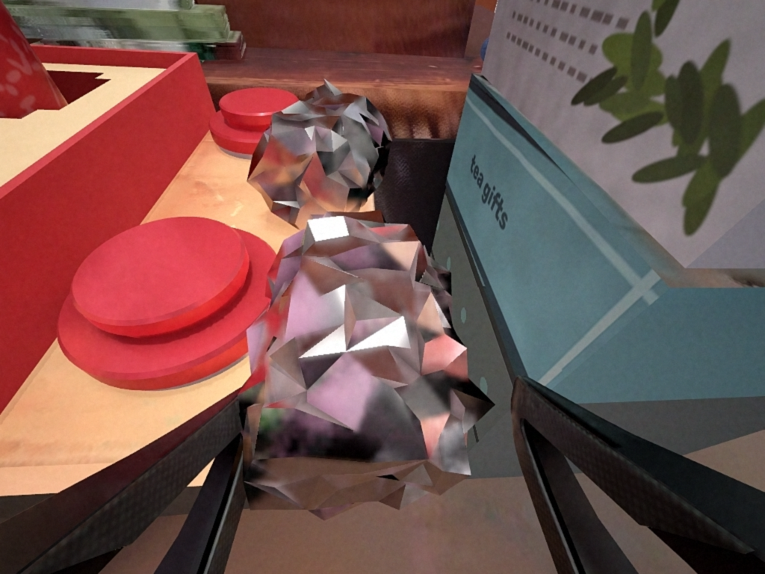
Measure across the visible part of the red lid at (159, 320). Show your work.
Actual size: about 8.3 cm
Edges: (132, 390), (200, 217)
Apparent size = sqrt((200 - 132)^2 + (390 - 217)^2) = 186 px
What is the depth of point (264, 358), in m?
0.095
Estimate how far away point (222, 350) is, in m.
0.127
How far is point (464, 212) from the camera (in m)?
0.368
